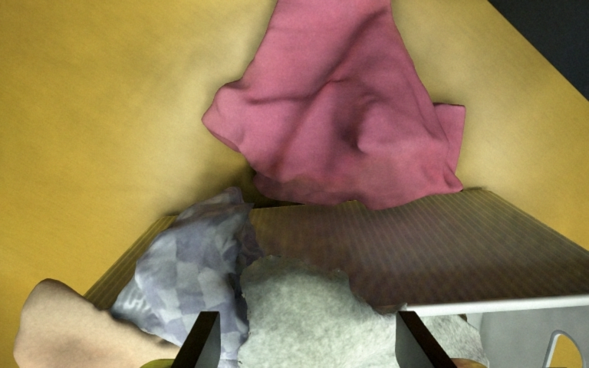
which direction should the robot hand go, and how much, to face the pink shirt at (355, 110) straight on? right: 3.5 cm; up: 9.5 cm
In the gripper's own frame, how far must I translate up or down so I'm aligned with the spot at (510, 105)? up: 10.7 cm
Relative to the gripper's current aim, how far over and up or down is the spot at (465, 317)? right: 16.8 cm; down: 10.4 cm
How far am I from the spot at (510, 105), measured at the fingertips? about 27.5 cm
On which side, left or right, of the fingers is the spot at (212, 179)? left
